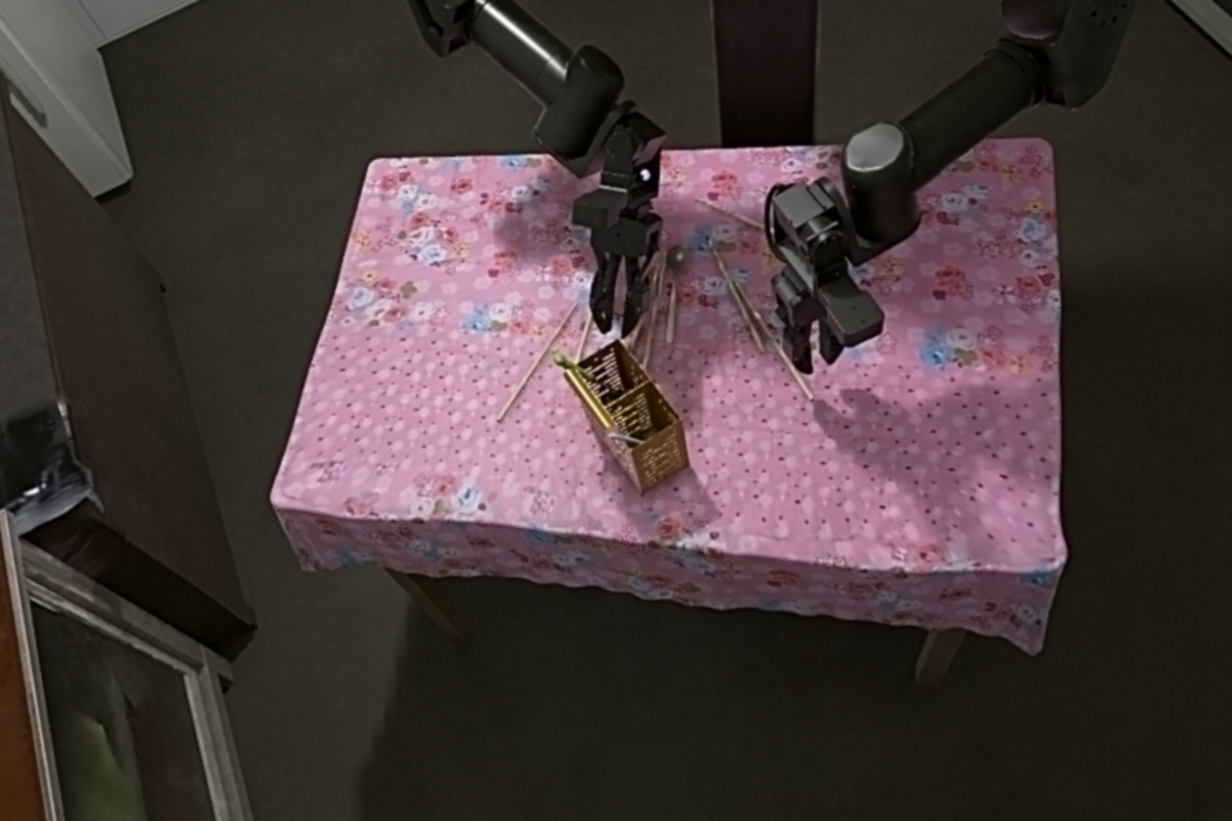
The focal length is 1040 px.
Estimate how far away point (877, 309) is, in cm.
113.4
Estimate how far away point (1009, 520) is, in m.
1.283
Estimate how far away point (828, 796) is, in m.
1.884
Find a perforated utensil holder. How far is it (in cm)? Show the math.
Location: (605, 419)
Opposite edges: (588, 355), (675, 474)
Size in the image = sqrt((675 - 588)^2 + (474 - 355)^2) = 147 px
Physical size ≈ 19.6 cm
Depth = focal length * physical size / size in the image = 1040 * 19.6 / 147 = 138.7 cm
